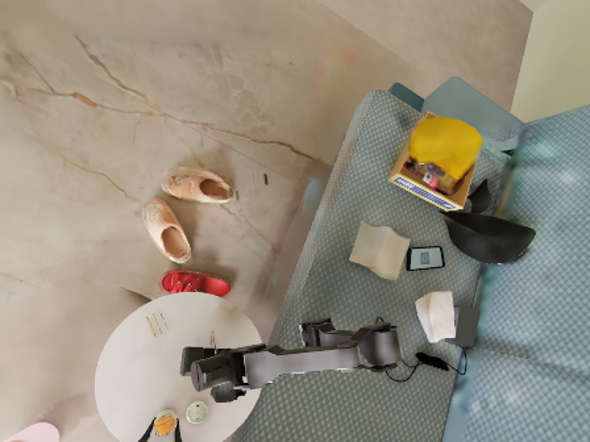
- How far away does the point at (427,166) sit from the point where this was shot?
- Roughly 46.9 inches
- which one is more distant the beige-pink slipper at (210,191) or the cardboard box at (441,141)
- The beige-pink slipper
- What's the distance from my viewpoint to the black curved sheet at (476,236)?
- Roughly 47.0 inches
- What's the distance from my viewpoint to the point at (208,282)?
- Roughly 53.7 inches
